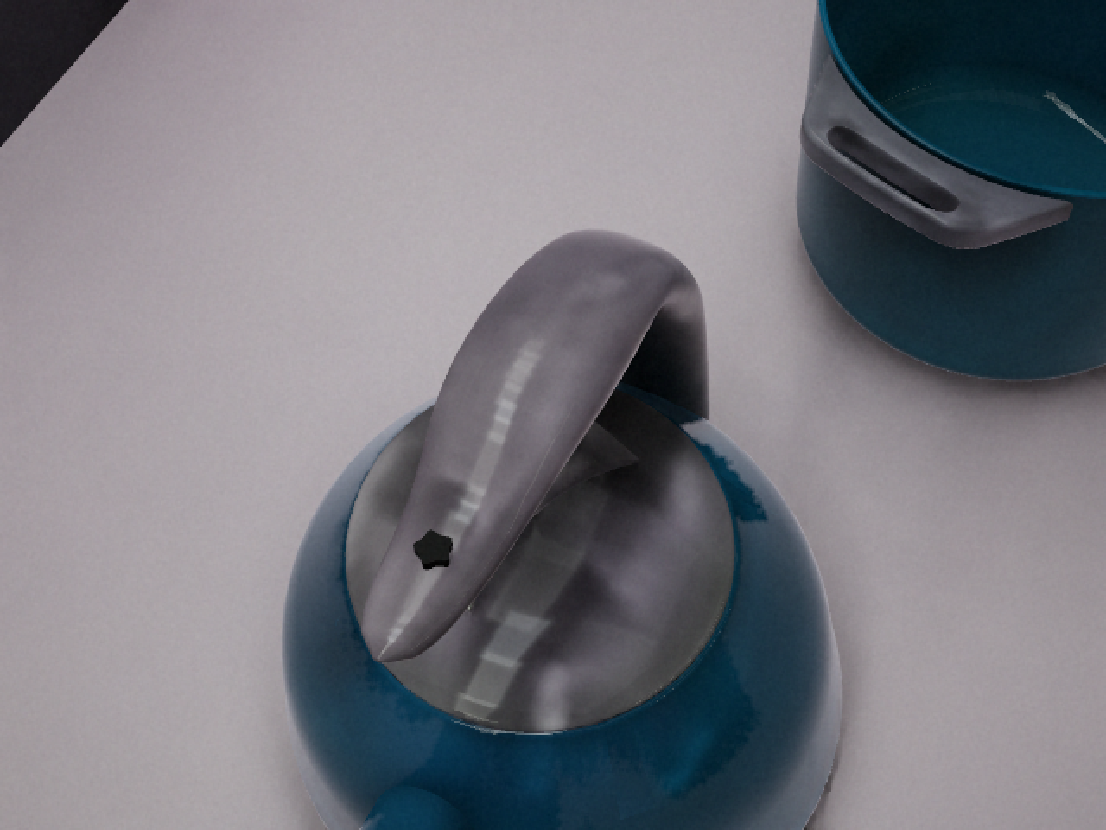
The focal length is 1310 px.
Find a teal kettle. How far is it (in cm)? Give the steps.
Location: (356, 747)
Edge pixels: (306, 529), (801, 529)
Size in pixels = 801 - 306 = 495 px
Real size ~ 10.0 cm
Distance = focal length * real size / size in pixels = 1310 * 10.0 / 495 = 26.5 cm
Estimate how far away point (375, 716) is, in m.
0.240
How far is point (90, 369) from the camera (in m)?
0.356
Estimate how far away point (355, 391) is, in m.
0.349
